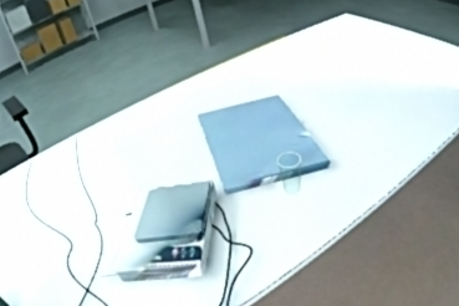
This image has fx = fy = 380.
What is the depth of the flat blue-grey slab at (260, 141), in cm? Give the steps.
Physical size: about 21.4 cm
Edges: (211, 154), (307, 130)
Size in the image = sqrt((307 - 211)^2 + (154 - 130)^2) = 99 px
Distance from the camera = focal length * physical size / size in the image = 380 * 21.4 / 99 = 82.1 cm
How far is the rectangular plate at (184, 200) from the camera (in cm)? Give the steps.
Physical size: about 12.2 cm
Edges: (140, 216), (207, 208)
Size in the image = sqrt((207 - 140)^2 + (216 - 208)^2) = 67 px
Distance from the camera = focal length * physical size / size in the image = 380 * 12.2 / 67 = 69.2 cm
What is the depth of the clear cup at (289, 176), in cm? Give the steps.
Physical size: about 7.7 cm
Edges: (289, 152), (289, 194)
Size in the image = 194 - 152 = 42 px
Distance from the camera = focal length * physical size / size in the image = 380 * 7.7 / 42 = 69.7 cm
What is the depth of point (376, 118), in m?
0.821
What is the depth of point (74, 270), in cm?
65.0
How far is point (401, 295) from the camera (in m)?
0.485
